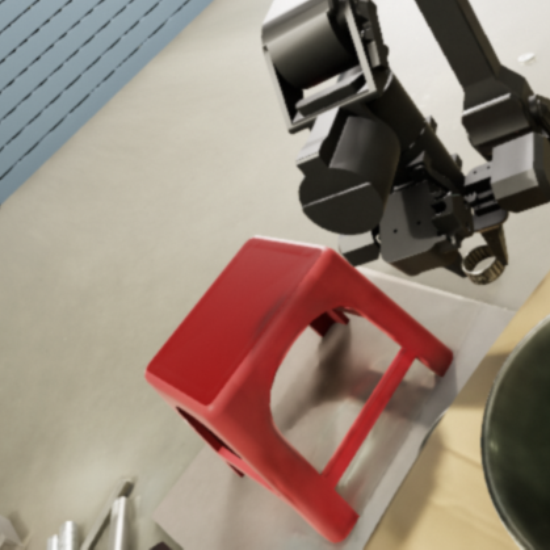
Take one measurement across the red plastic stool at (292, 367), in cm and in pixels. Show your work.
Physical size ≈ 29.7 cm
Edges: (202, 295), (369, 429)
Size in pixels = √((369 - 202)² + (429 - 295)²) = 214 px
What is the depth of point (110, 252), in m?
2.078
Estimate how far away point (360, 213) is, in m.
0.430
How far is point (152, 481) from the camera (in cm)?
117.6
